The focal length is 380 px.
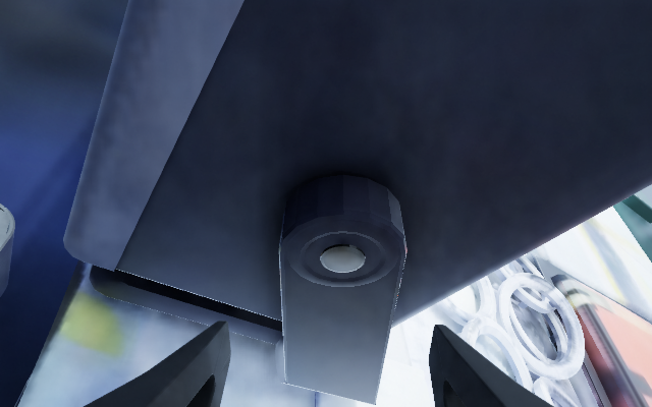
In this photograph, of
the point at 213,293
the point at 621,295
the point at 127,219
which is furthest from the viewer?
the point at 621,295

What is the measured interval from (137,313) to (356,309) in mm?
105

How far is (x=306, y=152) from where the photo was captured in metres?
0.087

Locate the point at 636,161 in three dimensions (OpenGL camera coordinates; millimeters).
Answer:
(72, 10, -87)

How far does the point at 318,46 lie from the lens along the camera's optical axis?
0.227ft

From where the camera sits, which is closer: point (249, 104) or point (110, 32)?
point (249, 104)

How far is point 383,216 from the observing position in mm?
84

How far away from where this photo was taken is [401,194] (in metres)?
0.096

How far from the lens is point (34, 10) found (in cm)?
116.9

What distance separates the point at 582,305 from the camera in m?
0.365

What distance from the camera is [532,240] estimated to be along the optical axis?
0.109 m

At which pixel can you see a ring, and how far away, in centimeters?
[508, 287], 31.5 centimeters

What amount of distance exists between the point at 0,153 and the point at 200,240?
103.9 centimetres

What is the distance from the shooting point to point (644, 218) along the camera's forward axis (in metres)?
1.112

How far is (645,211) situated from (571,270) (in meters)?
0.907

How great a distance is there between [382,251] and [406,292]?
0.048 metres

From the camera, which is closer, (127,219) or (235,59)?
(235,59)

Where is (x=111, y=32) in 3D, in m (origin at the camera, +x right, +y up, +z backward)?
(-0.746, 0.597, -1.315)
